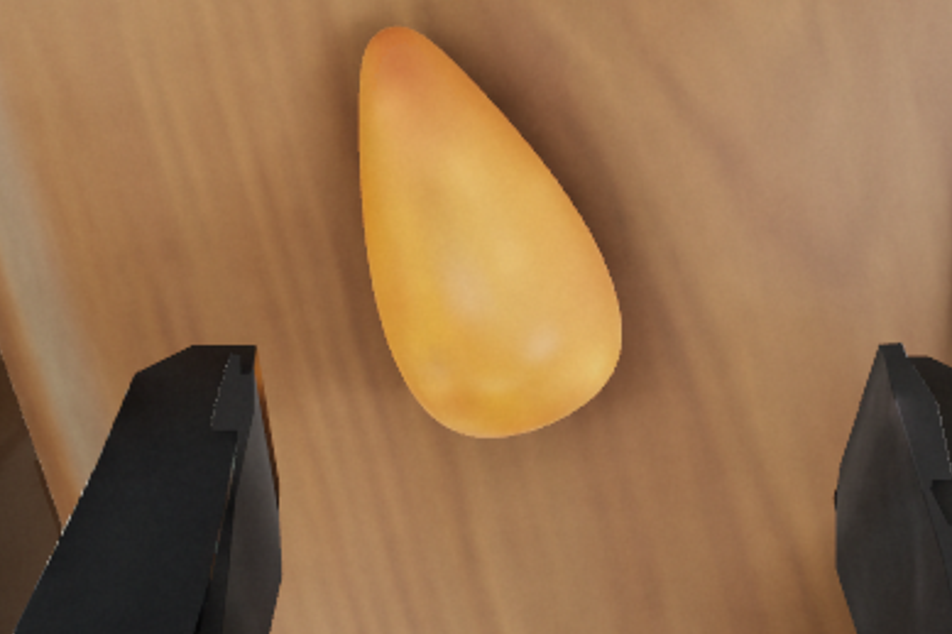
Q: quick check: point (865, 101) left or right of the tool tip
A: right
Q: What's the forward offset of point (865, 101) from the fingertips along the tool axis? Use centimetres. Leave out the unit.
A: 8.1
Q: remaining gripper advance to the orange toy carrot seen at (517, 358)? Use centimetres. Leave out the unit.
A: 3.7
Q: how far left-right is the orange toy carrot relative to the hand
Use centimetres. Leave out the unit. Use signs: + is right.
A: -0.2
